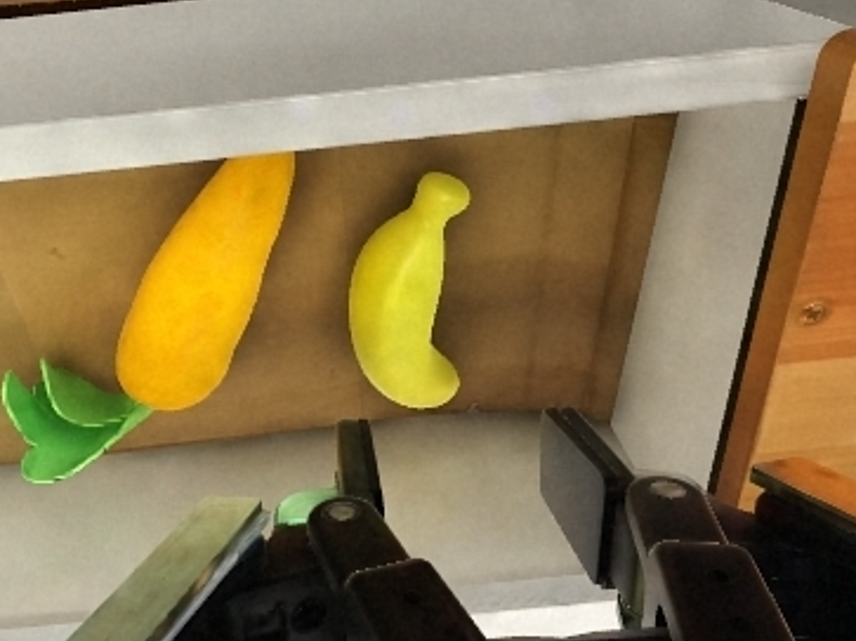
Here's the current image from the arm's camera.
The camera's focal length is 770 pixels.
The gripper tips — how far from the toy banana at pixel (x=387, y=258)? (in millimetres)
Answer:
Estimated at 88 mm.
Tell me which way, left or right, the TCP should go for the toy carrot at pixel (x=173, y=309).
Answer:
left
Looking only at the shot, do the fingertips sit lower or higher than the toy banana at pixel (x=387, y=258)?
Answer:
In the shot, the fingertips appear lower than the toy banana at pixel (x=387, y=258).
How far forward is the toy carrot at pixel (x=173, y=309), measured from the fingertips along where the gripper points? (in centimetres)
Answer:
7.3 cm or so.
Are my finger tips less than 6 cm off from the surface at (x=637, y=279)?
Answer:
no
